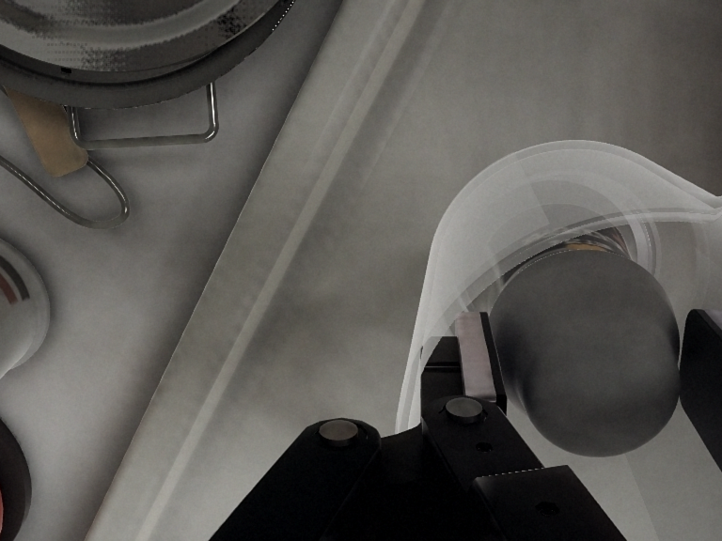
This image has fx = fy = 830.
1. How much distance separates the camera from the surface at column 201, row 73 (centimeters)? Answer in a sentence.
It's roughly 17.4 centimeters from the lens.
2. How much distance separates the camera from the surface at column 495, row 540 (centimeters)? Answer in a sentence.
It's roughly 9.2 centimeters from the lens.
3. How much distance separates the camera from the surface at column 124, row 33 (centimeters)? Answer in a sentence.
It's roughly 17.1 centimeters from the lens.
4. How much distance separates the camera from the surface at column 243, row 214 (centimeters)? Answer in a sentence.
It's roughly 19.4 centimeters from the lens.
5. How much distance separates the camera from the surface at column 10, row 515 (centimeters)? Answer in a sentence.
It's roughly 25.3 centimeters from the lens.
6. How much distance separates the camera from the surface at column 447, row 38 (centimeters)? Answer in a sentence.
It's roughly 20.1 centimeters from the lens.
7. Please report the distance between the lens and the surface at column 614, row 136. (in centimeters) Answer in a sentence.
That's 20.7 centimeters.
8. If you measured straight from the surface at column 614, row 136 to the surface at column 495, row 540 with a ruler, what would you get (centimeters)? Answer in a sentence.
They're about 14.0 centimeters apart.
